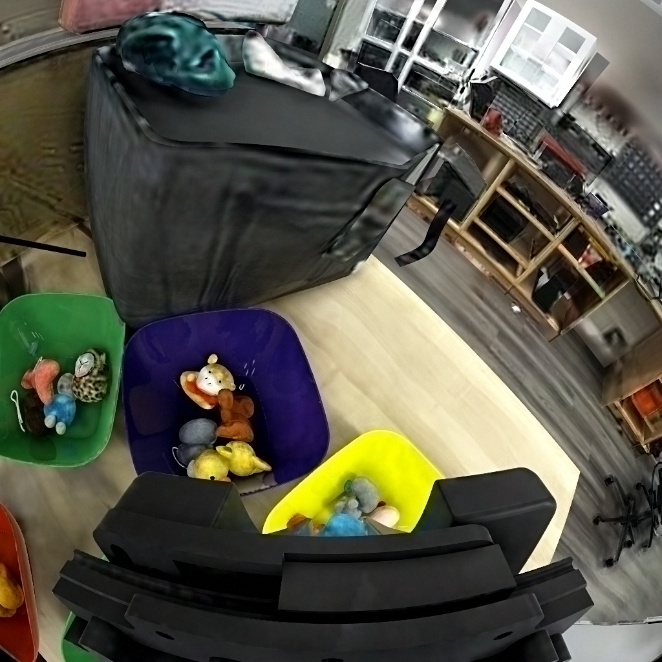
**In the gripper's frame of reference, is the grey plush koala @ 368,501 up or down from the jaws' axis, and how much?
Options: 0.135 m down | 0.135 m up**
0.135 m down

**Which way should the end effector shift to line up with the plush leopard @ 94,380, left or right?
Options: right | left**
left

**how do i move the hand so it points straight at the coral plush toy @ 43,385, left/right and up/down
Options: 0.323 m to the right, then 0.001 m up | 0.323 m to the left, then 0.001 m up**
0.323 m to the left, then 0.001 m up

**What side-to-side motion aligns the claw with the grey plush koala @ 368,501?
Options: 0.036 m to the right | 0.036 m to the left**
0.036 m to the right

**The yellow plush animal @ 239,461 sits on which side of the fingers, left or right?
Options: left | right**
left

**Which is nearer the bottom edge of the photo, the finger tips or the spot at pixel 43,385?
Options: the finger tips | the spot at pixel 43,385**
the finger tips

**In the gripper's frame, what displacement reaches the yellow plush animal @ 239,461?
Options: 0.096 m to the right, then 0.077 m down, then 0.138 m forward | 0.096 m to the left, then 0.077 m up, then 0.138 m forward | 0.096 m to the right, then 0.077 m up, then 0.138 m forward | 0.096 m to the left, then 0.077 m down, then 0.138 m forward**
0.096 m to the left, then 0.077 m down, then 0.138 m forward

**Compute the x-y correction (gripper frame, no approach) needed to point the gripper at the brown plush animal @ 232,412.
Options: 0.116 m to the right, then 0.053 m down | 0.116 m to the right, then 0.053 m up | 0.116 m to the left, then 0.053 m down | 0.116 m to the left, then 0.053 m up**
0.116 m to the left, then 0.053 m down

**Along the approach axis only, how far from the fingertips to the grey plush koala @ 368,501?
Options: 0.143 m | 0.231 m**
0.143 m

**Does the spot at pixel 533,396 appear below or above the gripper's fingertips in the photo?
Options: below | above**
above

